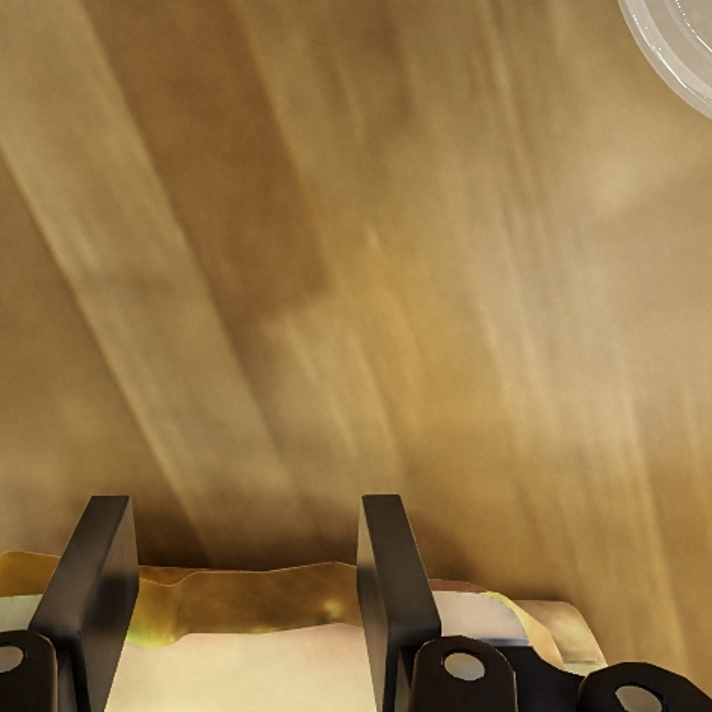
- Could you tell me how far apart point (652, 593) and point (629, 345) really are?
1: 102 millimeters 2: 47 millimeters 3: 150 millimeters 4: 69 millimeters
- 4
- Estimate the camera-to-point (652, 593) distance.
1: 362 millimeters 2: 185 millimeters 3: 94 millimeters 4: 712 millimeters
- 2
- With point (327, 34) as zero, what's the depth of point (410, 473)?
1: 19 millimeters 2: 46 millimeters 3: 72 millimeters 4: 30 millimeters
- 4
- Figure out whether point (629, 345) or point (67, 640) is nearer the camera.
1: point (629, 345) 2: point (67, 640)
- 2
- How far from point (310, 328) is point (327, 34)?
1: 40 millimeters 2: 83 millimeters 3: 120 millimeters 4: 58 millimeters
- 4
